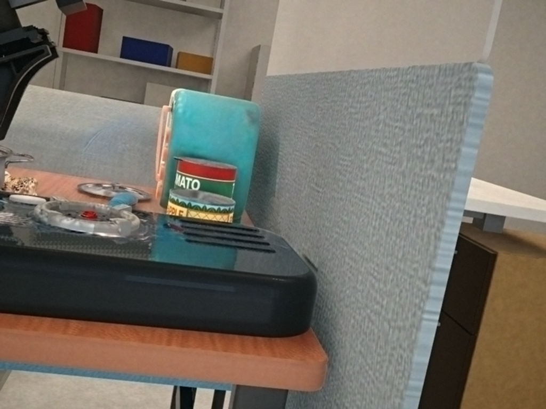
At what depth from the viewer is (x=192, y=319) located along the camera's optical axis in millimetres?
420

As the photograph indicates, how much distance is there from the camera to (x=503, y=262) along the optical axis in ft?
4.870

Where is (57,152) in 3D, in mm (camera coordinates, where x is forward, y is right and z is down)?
(1010, -346, -84)

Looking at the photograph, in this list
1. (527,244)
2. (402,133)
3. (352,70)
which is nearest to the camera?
(402,133)

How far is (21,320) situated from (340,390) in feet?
0.690

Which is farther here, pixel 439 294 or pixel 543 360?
pixel 543 360

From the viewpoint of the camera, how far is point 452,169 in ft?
1.020

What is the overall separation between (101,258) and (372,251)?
0.175 m

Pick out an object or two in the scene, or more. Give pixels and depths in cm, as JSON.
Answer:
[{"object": "cooking pot", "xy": [4, 155], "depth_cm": 47.1}, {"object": "dark stove", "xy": [88, 248], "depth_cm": 41.7}, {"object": "silver pot lid", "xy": [91, 189], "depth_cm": 83.8}, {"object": "white stove button", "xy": [23, 198], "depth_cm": 52.3}]

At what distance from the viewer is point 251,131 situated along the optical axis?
29.07 inches

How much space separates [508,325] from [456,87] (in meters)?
1.336

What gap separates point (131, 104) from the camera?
109.9cm

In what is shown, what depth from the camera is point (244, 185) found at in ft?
2.451

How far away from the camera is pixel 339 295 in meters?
0.453

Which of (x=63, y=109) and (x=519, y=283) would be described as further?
(x=519, y=283)

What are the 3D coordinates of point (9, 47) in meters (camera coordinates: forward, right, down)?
(0.659, -0.276, -0.164)

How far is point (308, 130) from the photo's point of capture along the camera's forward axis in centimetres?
61.8

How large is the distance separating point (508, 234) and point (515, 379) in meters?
0.439
